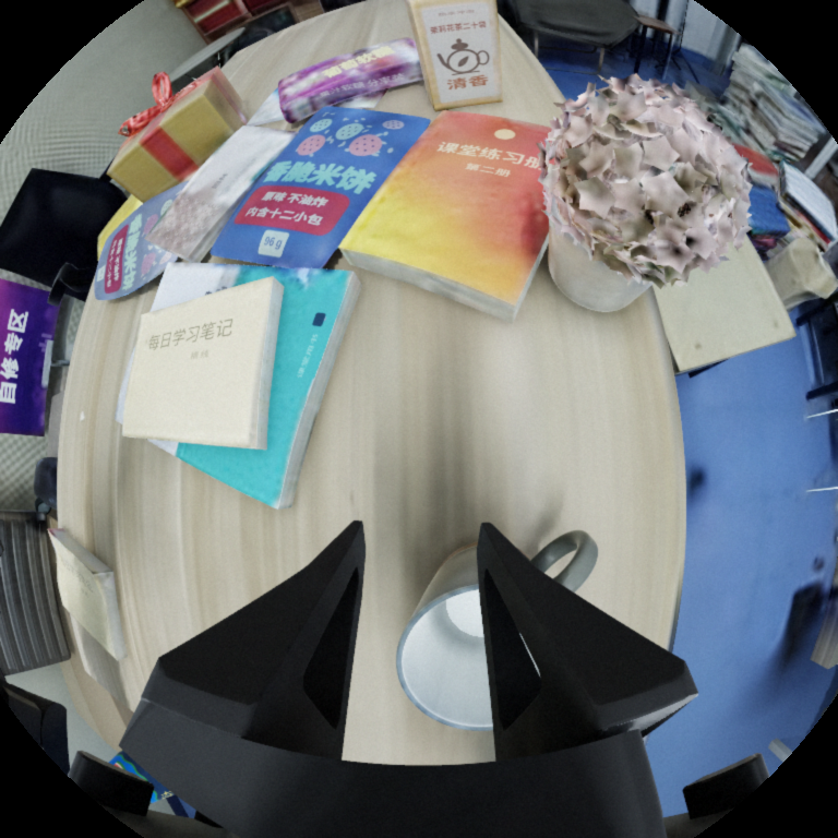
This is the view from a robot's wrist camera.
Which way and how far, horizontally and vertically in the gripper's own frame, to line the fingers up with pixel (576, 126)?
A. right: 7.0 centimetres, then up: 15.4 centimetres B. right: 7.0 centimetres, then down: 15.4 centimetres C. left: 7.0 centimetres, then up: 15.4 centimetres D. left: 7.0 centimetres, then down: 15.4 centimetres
A
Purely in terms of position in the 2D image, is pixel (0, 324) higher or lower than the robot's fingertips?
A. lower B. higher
B
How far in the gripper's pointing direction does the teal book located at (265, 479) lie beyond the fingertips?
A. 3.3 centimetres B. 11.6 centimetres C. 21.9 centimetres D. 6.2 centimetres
B
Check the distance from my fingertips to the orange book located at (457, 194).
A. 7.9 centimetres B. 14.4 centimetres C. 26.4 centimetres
C
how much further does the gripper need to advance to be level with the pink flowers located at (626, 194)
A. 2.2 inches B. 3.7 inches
A
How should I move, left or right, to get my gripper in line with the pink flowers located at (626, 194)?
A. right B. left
A
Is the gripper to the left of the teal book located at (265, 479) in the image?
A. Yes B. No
B
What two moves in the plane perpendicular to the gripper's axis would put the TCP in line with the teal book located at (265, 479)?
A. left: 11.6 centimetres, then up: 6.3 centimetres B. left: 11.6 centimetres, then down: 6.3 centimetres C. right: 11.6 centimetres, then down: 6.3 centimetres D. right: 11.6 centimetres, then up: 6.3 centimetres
B
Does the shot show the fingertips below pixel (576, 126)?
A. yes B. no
A
